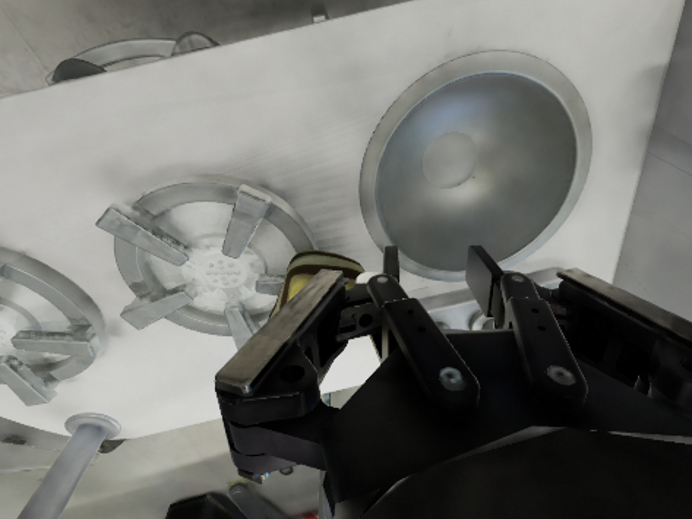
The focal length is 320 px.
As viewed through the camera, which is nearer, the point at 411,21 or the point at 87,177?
the point at 411,21

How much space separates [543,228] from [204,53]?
24.9cm

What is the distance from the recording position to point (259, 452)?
0.083m

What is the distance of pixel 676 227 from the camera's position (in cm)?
18.5

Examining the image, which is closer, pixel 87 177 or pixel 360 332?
pixel 360 332

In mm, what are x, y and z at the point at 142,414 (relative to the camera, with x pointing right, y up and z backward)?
(-192, -149, -346)

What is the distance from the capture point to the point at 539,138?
0.715 ft

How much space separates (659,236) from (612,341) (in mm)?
180

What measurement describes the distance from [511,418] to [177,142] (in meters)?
0.213

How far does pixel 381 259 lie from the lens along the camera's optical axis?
9.63 inches

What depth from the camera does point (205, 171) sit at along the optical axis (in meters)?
0.207

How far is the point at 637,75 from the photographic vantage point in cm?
16.8

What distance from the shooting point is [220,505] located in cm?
150.0

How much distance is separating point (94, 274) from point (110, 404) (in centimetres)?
15.6

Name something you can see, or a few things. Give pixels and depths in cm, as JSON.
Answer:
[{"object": "sink bowl", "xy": [460, 149], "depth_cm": 25.5}]

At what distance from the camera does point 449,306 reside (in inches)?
9.96

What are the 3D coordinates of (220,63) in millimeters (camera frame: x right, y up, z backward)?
(-64, 104, -173)

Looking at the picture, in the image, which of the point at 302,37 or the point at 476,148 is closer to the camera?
the point at 302,37
